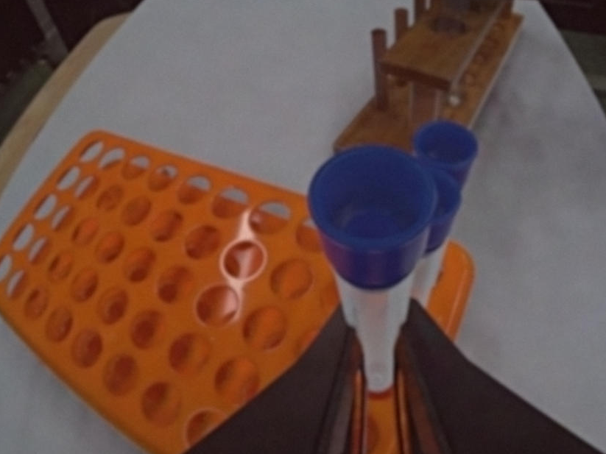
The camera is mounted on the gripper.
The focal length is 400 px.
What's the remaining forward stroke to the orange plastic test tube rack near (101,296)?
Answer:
Looks like 4.1 centimetres.
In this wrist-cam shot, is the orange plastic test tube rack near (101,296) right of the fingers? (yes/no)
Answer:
no
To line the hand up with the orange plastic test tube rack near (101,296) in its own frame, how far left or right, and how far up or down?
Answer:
Move 11.6 centimetres to the left and 3.2 centimetres down.
